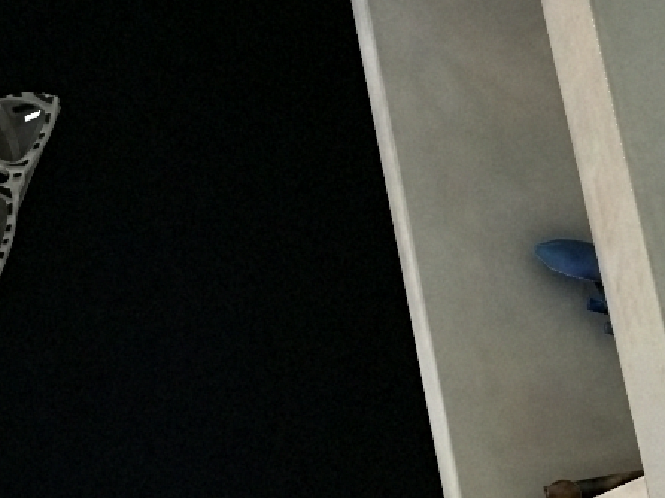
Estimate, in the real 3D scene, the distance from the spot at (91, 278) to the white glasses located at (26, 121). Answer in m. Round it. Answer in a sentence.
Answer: The estimated distance from the white glasses located at (26, 121) to the spot at (91, 278) is 0.10 m.
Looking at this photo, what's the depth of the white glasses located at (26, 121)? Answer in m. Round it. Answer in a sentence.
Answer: In camera coordinates, the white glasses located at (26, 121) have a depth of 0.94 m.
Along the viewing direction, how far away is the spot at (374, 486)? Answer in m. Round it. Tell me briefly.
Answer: The spot at (374, 486) sits 0.94 m from the camera.
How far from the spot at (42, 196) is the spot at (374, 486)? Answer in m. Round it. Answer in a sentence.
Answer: The actual distance between the spot at (374, 486) and the spot at (42, 196) is close to 0.26 m.
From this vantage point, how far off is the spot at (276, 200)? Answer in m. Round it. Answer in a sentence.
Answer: The spot at (276, 200) has a depth from the camera of 0.98 m.
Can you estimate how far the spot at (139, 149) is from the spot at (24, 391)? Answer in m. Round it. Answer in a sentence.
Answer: Measured in 3D, the distance from the spot at (24, 391) to the spot at (139, 149) is 0.16 m.
